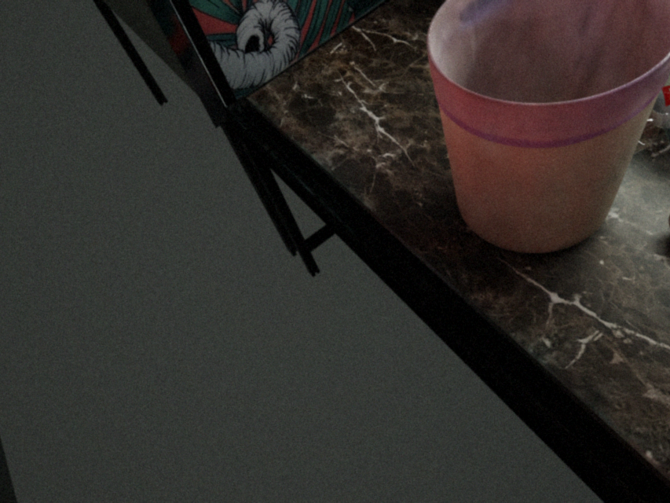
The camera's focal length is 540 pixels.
the bin @ (492,187) camera range ... 682 mm
the spot at (4,463) depth from viewpoint ... 1637 mm
more distant of the spot at (414,31) / the spot at (612,308) ... The spot at (414,31)
camera range to the spot at (447,186) ... 886 mm
closer to viewer the spot at (444,306) vs the spot at (374,60) ... The spot at (444,306)
depth to the spot at (472,361) ... 808 mm
